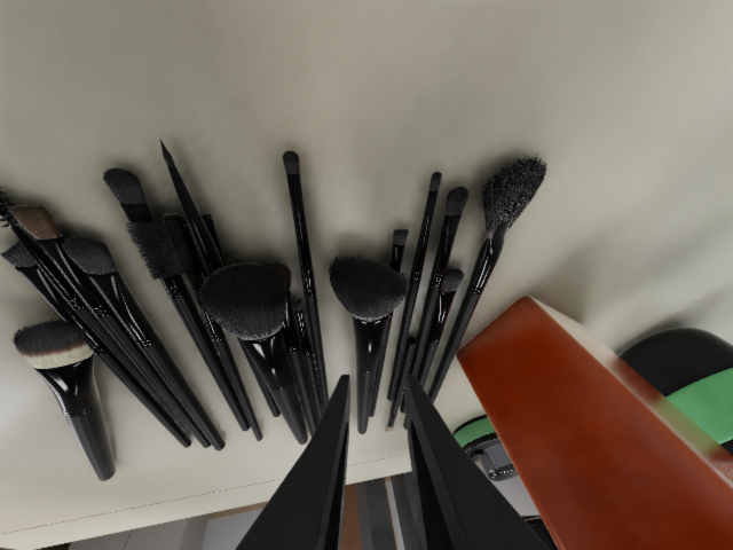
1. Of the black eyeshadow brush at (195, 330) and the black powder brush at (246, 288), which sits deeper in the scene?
The black eyeshadow brush
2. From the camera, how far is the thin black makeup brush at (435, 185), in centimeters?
9.3 centimeters
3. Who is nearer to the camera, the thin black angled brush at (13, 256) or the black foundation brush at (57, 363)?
The thin black angled brush
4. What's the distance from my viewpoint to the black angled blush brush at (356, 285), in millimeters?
98 millimeters
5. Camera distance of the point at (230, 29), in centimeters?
6.3 centimeters
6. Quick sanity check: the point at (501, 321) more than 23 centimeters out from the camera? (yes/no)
No
